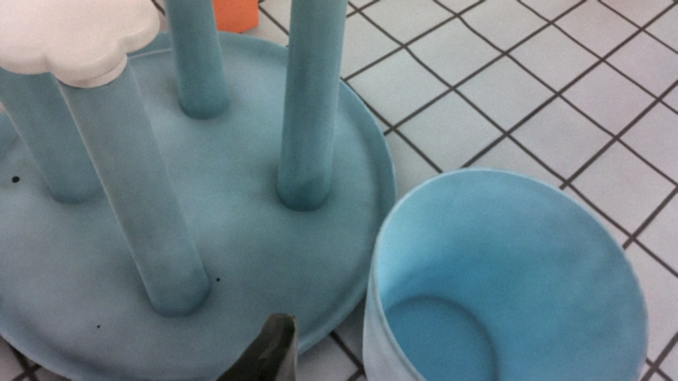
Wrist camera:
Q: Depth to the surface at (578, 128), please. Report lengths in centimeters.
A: around 28.6 centimeters
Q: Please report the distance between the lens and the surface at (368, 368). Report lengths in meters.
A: around 0.180 meters
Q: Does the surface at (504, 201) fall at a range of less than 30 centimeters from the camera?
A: yes
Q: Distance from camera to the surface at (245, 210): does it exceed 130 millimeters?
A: yes
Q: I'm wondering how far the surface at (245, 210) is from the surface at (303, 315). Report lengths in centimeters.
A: around 5.4 centimeters
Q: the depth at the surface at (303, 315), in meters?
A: around 0.211 meters
